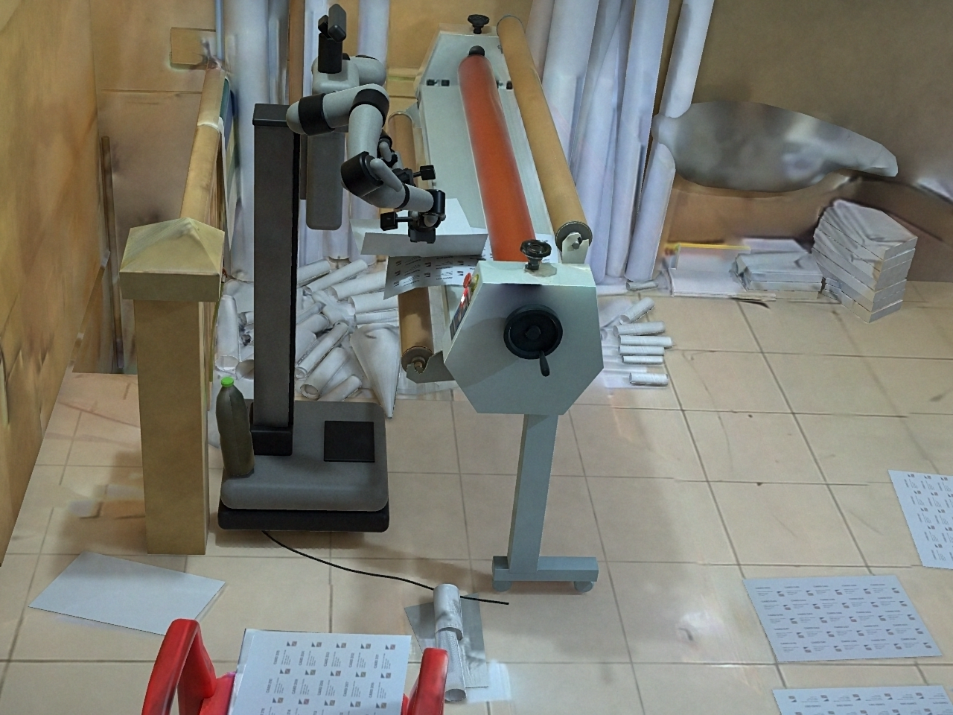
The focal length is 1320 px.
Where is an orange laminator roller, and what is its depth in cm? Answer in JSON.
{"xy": [499, 191], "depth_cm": 368.9}
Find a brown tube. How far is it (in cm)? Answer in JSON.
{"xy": [572, 213], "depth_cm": 326.0}
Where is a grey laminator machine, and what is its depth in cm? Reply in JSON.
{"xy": [480, 343], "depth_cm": 320.9}
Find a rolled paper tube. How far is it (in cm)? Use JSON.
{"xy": [452, 624], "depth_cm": 351.5}
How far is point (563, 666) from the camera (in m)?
3.507
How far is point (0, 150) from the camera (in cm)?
346.5
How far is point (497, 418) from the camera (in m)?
4.449
